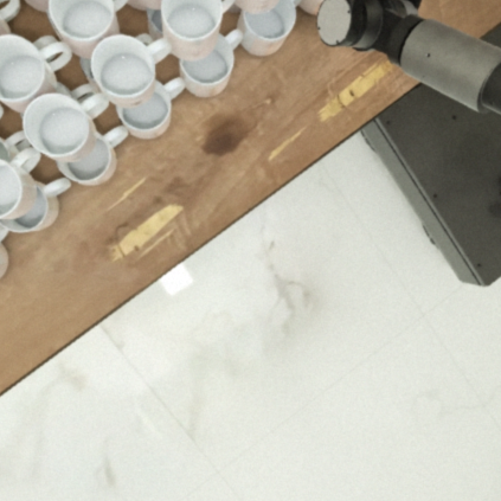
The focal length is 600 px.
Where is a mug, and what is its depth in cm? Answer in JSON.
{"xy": [88, 5], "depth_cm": 87.7}
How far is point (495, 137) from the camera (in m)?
1.45
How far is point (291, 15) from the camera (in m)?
0.94
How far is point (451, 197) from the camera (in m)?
1.45
